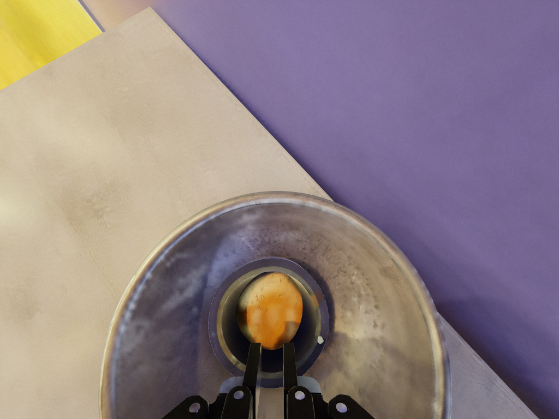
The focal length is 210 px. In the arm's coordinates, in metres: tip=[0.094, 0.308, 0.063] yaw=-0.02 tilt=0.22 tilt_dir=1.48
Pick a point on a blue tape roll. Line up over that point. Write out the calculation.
Blue tape roll: pixel (230, 335)
Spot straight below the gripper: (273, 332)
Error right in the picture ~ -0.035 m
Error up in the picture ~ 0.004 m
Picture right, in the arm's axes = (cos(yaw), sin(yaw)) = (cos(-0.02), sin(-0.02)) = (1.000, -0.020)
Picture up, in the arm's axes = (-sin(yaw), cos(yaw)) = (0.020, 1.000)
Move = error right * picture right + error up * picture up = -0.035 * (1.000, -0.020) + 0.004 * (0.020, 1.000) = (-0.035, 0.005) m
Goal = tip + move = (0.094, 0.308) + (-0.035, 0.005) = (0.059, 0.313) m
Length of the move = sqrt((-0.035)**2 + 0.005**2) = 0.035 m
Lined up already (within 0.02 m)? 0.035 >= 0.02, so no
